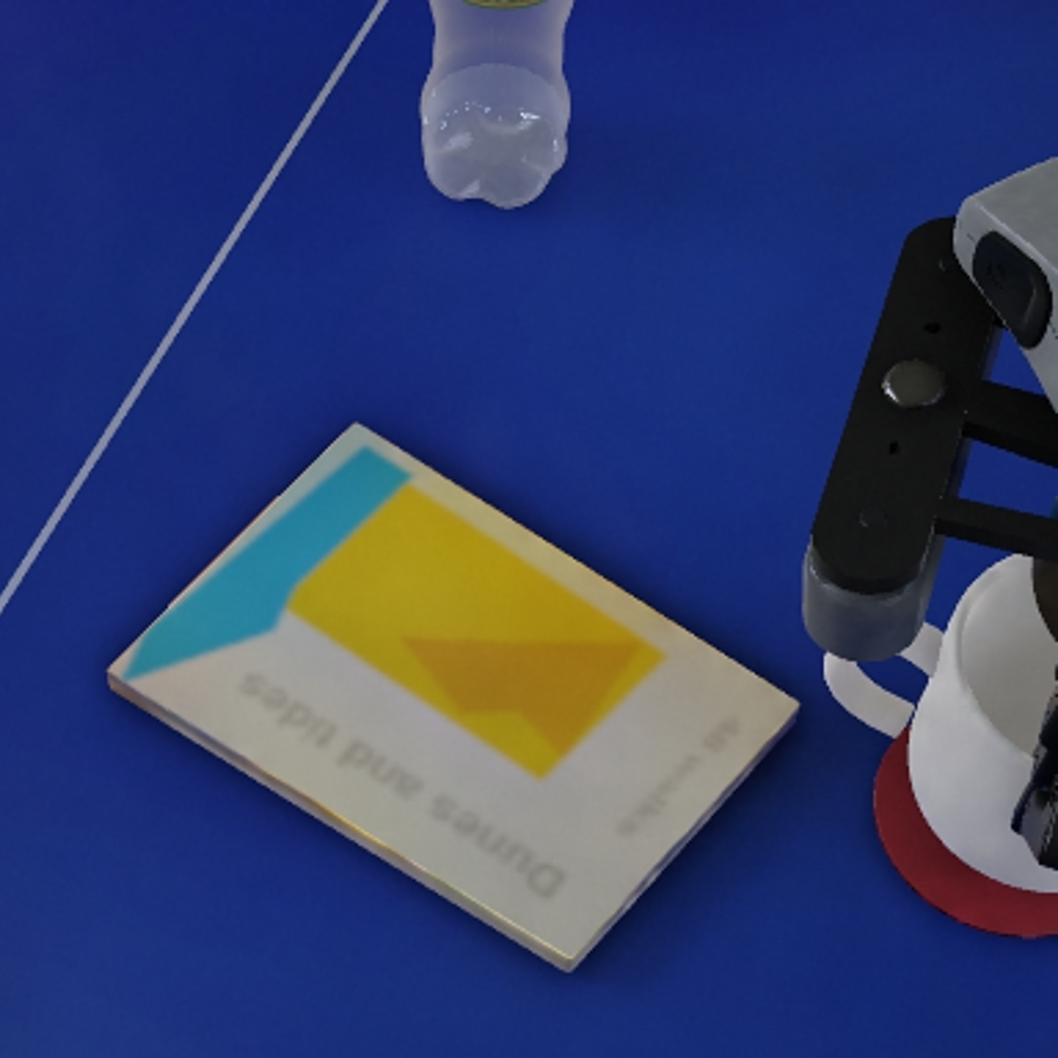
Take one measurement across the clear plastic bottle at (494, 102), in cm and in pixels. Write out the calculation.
Physical size ≈ 6.1 cm
Opposite edges: (421, 101), (570, 105)
Size in pixels = √((570 - 421)² + (105 - 101)²) = 149 px
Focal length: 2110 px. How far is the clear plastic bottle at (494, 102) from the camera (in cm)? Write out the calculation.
Depth = focal length × physical size / size in pixels = 2110 × 6.1 / 149 = 86.4 cm
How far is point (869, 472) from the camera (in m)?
0.501
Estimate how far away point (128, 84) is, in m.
0.945
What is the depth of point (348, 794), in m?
0.728
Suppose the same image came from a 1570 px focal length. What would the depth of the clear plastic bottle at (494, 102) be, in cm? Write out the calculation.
Depth = focal length × physical size / size in pixels = 1570 × 6.1 / 149 = 64.3 cm
